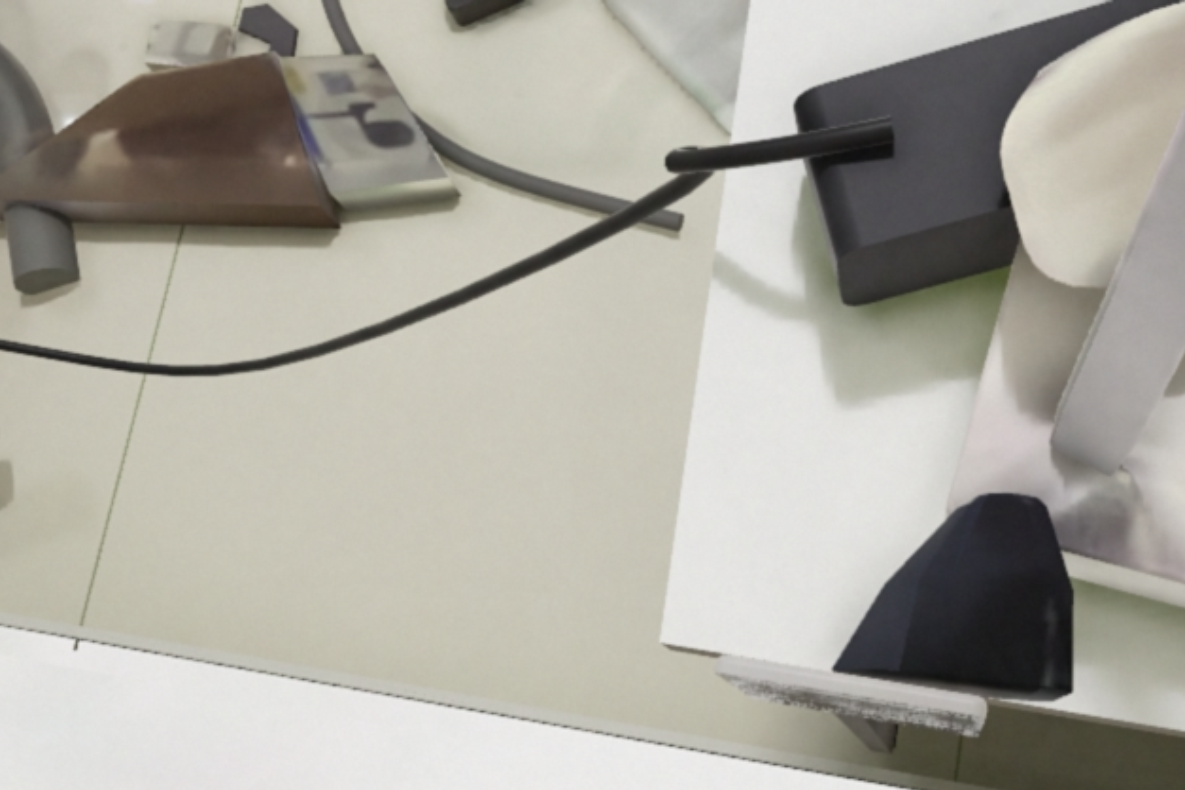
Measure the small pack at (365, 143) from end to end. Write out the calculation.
Real size ≈ 14.6 cm
Edges: (314, 56), (401, 203)
Size in pixels = sqrt((401 - 314)^2 + (203 - 56)^2) = 171 px
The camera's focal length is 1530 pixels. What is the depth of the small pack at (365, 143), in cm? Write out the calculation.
Distance from the camera = focal length * real size / size in pixels = 1530 * 14.6 / 171 = 130.6 cm
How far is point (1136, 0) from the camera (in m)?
0.36
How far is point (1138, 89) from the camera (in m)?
0.33
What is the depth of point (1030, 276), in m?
0.36
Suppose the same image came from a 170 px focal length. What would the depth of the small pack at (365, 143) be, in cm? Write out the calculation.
Distance from the camera = focal length * real size / size in pixels = 170 * 14.6 / 171 = 14.5 cm
